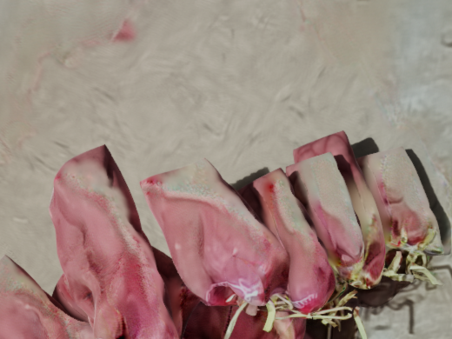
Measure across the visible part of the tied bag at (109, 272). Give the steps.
Real size ≈ 13.8 cm
Edges: (68, 284), (155, 260)
Apparent size = √((155 − 68)² + (284 − 260)²) = 90 px
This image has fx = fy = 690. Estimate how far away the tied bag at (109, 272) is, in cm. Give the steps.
Depth = focal length × real size / apparent size = 690 × 13.8 / 90 = 105.8 cm
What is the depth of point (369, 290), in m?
1.46
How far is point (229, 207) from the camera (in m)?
1.14
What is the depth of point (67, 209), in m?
1.10
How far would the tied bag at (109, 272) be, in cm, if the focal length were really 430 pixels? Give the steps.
Depth = focal length × real size / apparent size = 430 × 13.8 / 90 = 65.9 cm
